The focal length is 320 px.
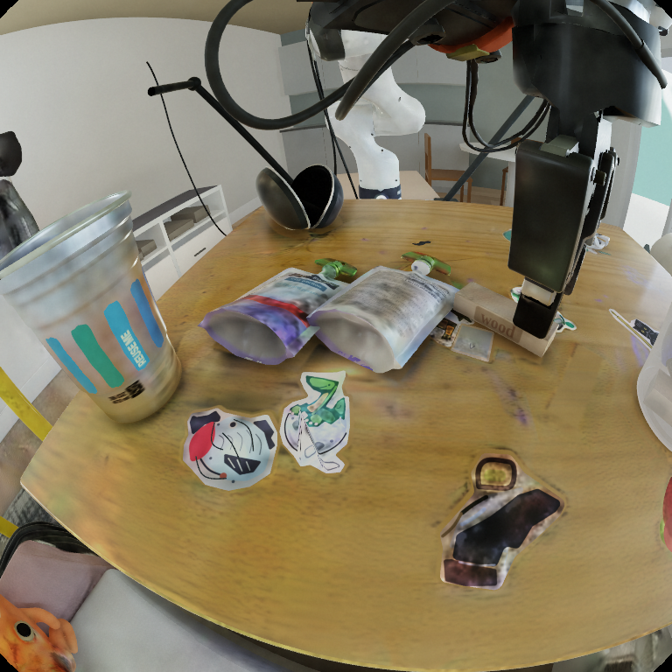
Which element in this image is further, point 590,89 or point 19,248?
point 19,248

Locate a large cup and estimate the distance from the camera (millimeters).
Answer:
[123, 334], 142 millimeters

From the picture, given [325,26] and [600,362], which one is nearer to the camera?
[325,26]

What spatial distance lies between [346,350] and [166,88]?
2.771 feet

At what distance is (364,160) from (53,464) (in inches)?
32.71

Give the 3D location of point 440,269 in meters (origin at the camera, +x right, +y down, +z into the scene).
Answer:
(0.086, -0.055, 0.248)

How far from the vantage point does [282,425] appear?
166 millimetres

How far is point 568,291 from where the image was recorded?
17.6cm

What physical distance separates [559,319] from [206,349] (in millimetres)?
270

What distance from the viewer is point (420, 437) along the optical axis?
0.151 meters

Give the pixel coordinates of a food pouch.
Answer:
[413,304]

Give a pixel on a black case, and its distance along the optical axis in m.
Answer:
(292, 208), 0.331 m

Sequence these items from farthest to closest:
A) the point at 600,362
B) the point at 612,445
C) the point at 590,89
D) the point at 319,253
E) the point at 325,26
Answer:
the point at 319,253 > the point at 600,362 > the point at 612,445 > the point at 325,26 > the point at 590,89

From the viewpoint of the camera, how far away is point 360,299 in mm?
198

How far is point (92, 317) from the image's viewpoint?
0.405 feet

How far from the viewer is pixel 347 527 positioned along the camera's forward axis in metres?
0.121

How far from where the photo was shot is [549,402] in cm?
15.4

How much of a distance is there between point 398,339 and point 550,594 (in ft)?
0.501

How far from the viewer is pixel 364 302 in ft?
0.641

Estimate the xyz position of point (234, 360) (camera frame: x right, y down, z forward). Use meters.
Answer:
(-0.070, 0.016, 0.210)

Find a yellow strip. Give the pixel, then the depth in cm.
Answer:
(21, 410), 57.2 cm
